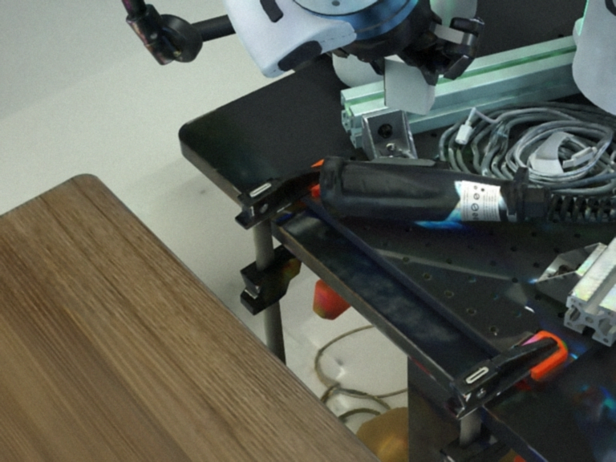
**Question:** Out of pixel x=435, y=369 and pixel x=513, y=90, which one is the farther away?
**Answer:** pixel x=513, y=90

**Question:** Pixel x=520, y=354 is how far from the camera, in inches?
**Answer:** ~34.3in

**Question:** How far is pixel x=274, y=422 from where the picture was taken, in inches?
**Answer:** ~35.4in

**Question:** For this photo, is pixel x=115, y=71 or pixel x=169, y=447 closer to the camera?
**Answer:** pixel x=169, y=447

**Question:** Say the depth of pixel x=281, y=368. Give it in inches.
**Answer:** ~36.8in

**Question:** Give an estimate of the distance between pixel x=435, y=369 and pixel x=274, y=422. Give it in inches.
**Answer:** ~5.2in

**Question:** Compute the norm of the vector from pixel x=169, y=447 to pixel x=513, y=90. Give it in inches.
**Answer:** ~18.7in

